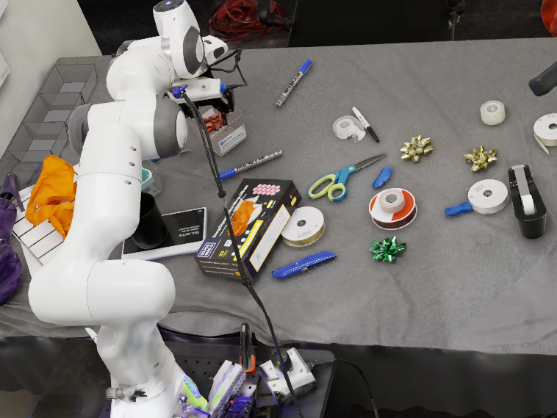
### Which one is farther, camera-wise: the surface at (283, 21) or the surface at (494, 405)?
The surface at (283, 21).

### Distance, the black tape dispenser at (527, 184) to the surface at (239, 238)? Write numbers in words.
Sixty centimetres.

### What's the camera depth reading for the white spool at (548, 133)? Write numbers in words.
Two hundred forty-three centimetres.

### Is distance camera to the black tape dispenser at (527, 184) smaller than 300 centimetres? Reply YES or NO.
YES.

### Taking 300 centimetres as the threshold, is the surface at (428, 244) beyond it from the camera? Reply YES or NO.
NO.

### closer to camera: the surface at (239, 238) or the surface at (401, 27)?
The surface at (239, 238).

### Is the clear compartment organizer at (43, 130) farther from the camera than the surface at (211, 284), or is it the other way around?
The clear compartment organizer at (43, 130).

